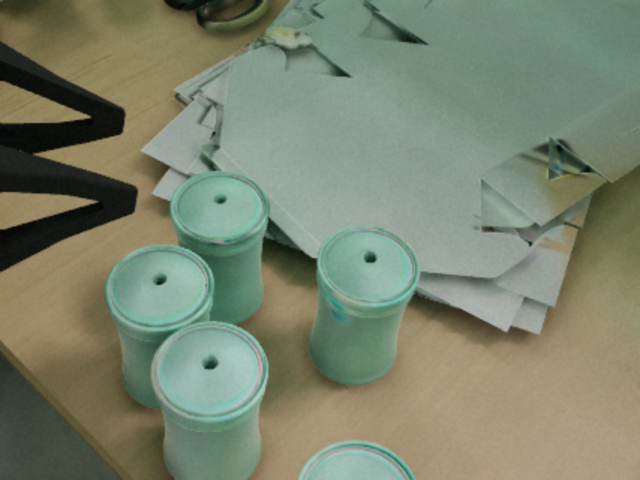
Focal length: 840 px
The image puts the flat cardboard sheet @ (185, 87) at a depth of 606 mm.
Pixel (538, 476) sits 438 mm from the camera.
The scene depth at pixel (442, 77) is 611 mm.
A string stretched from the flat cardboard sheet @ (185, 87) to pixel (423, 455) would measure 317 mm.
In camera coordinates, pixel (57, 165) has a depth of 343 mm.
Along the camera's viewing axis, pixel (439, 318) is 498 mm out.
